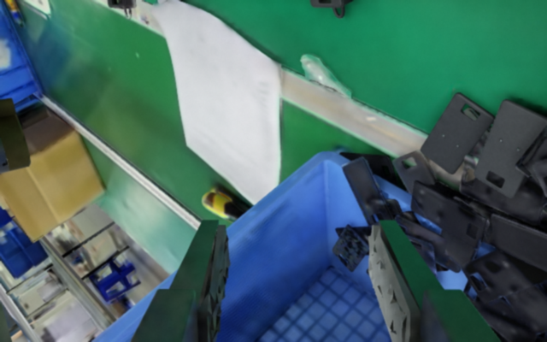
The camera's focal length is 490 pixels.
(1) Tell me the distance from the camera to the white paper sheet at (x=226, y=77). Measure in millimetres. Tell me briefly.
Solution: Close to 594 mm.
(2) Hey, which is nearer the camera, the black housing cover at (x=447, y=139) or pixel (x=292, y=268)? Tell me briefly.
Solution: Going with the black housing cover at (x=447, y=139).
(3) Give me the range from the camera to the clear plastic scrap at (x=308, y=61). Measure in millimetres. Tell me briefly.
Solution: 473 mm or so.
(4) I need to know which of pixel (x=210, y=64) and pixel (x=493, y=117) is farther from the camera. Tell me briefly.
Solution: Pixel (x=210, y=64) sits farther back.
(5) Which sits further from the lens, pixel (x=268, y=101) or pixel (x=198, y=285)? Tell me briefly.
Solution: Pixel (x=268, y=101) is farther.
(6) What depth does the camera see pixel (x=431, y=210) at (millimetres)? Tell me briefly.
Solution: I'd estimate 412 mm.
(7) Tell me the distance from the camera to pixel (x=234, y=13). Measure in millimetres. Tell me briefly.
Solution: Pixel (x=234, y=13) sits about 522 mm away.
